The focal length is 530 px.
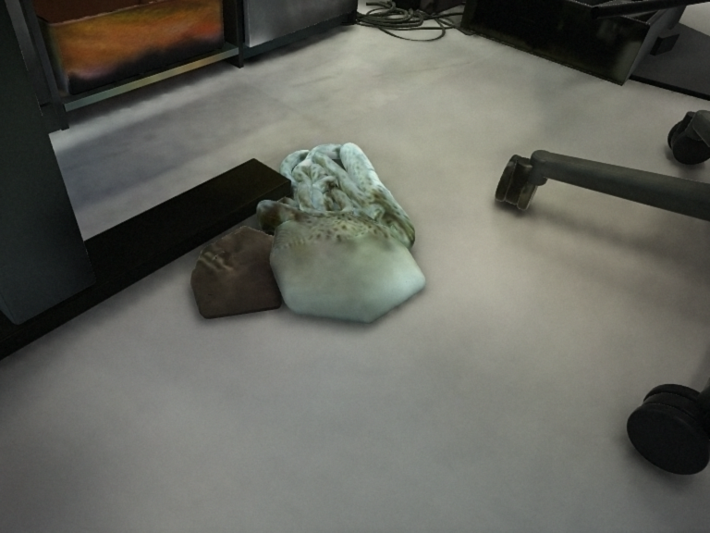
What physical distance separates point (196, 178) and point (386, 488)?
1.566ft

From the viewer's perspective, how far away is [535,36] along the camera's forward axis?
114.2 cm

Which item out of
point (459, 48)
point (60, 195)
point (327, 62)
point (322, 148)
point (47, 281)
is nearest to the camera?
point (60, 195)

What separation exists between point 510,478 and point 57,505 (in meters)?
0.36

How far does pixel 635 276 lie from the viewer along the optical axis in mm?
668

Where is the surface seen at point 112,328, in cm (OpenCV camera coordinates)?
(-24.1, 6.1, 52.7)

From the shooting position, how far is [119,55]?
2.576 feet

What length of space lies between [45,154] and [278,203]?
0.28m

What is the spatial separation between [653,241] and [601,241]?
0.08 m

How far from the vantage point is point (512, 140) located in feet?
2.91

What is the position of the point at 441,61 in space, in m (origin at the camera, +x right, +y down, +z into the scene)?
(0.178, -0.421, 1.093)

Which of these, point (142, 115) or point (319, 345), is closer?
point (319, 345)

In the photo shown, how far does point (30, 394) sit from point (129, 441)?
0.342 feet

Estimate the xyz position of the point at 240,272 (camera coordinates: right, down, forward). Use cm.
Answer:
(-12.3, 0.6, 57.4)

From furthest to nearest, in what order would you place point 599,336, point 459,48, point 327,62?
1. point 459,48
2. point 327,62
3. point 599,336

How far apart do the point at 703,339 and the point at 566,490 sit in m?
0.28

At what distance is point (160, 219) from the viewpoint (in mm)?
602

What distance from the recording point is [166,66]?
863 millimetres

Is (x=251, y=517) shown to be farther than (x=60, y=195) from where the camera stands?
No

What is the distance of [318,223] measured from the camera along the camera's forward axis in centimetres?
62.3

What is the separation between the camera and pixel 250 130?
2.693 ft

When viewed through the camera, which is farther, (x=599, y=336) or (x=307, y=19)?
(x=307, y=19)

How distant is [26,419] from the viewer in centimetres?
45.0
